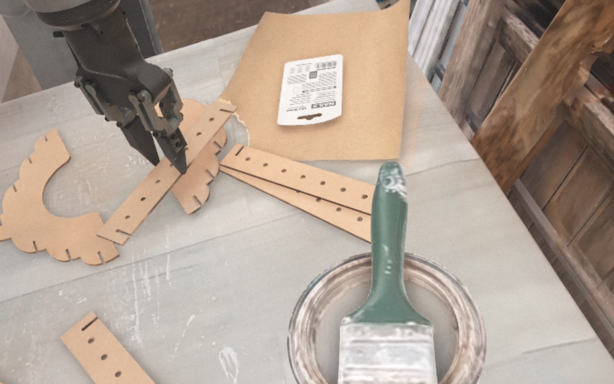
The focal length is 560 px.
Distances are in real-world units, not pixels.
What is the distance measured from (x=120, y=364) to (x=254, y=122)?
0.303 m

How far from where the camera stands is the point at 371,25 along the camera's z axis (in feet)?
2.413

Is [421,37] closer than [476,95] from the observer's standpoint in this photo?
No

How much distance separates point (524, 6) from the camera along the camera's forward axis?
0.967 metres

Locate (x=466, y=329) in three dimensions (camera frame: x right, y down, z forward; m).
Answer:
(0.086, 0.074, 0.304)

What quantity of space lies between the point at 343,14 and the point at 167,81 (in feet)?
1.211

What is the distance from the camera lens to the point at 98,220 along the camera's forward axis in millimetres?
592

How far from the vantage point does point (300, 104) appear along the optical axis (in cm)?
64.0

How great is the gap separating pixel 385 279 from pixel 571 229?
654mm

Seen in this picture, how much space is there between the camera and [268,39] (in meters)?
0.750

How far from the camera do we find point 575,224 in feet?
2.796

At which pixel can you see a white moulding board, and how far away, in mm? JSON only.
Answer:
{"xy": [426, 64], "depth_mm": 1194}

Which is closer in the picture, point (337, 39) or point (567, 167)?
point (337, 39)

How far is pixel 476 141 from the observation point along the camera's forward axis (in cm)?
94.2

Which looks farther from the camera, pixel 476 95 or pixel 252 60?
pixel 476 95

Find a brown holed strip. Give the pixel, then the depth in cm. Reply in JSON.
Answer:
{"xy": [112, 366], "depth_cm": 47.2}

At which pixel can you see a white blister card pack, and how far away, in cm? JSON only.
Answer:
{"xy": [316, 79], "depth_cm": 66.5}

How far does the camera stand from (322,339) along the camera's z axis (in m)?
0.319

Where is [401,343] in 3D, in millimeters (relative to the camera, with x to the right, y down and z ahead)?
(48, 77, 287)

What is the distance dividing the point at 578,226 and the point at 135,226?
2.143 feet
